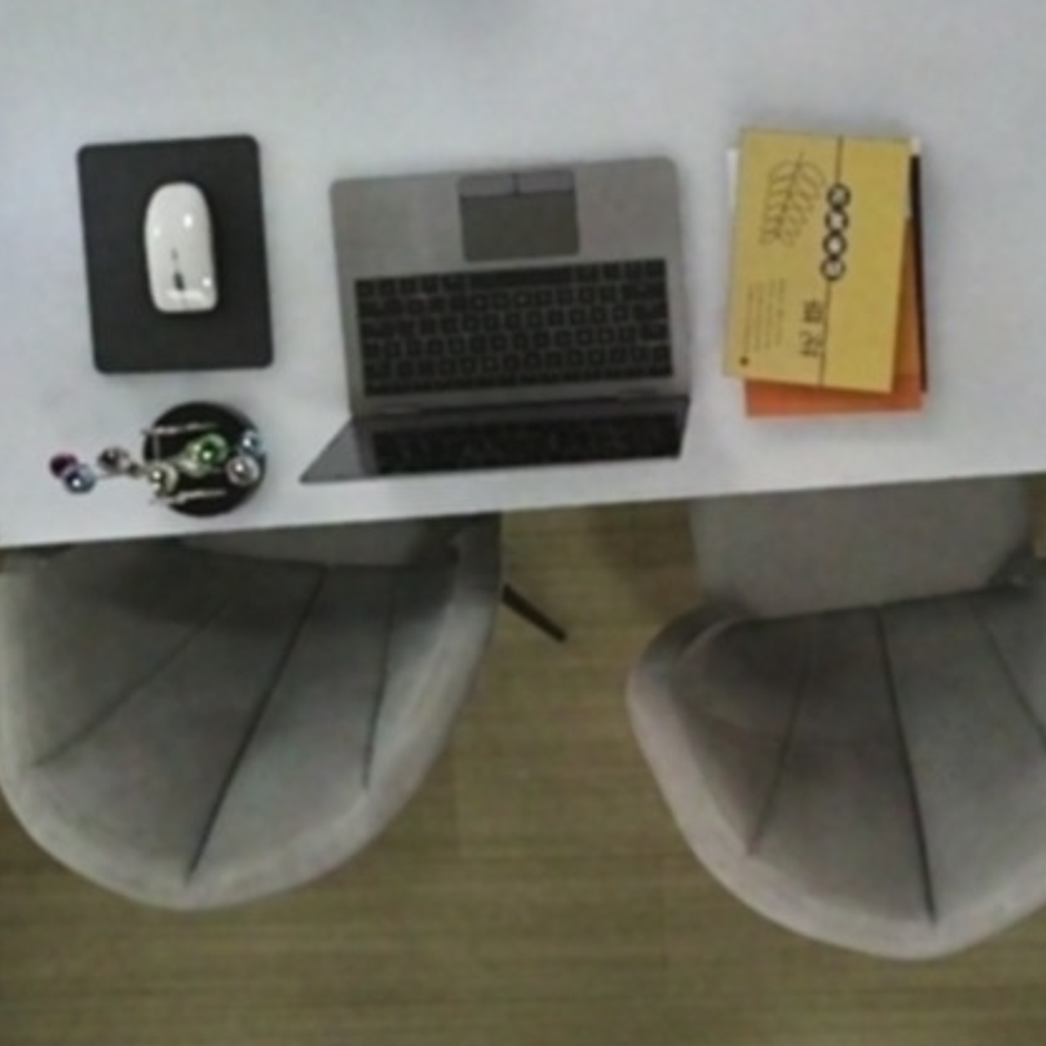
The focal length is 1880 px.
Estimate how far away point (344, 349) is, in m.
1.62
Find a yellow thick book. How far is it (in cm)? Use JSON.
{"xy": [826, 254], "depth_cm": 154.3}
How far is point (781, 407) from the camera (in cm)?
158.9
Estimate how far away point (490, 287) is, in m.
1.60
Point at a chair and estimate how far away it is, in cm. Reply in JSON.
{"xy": [859, 803], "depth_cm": 165.5}
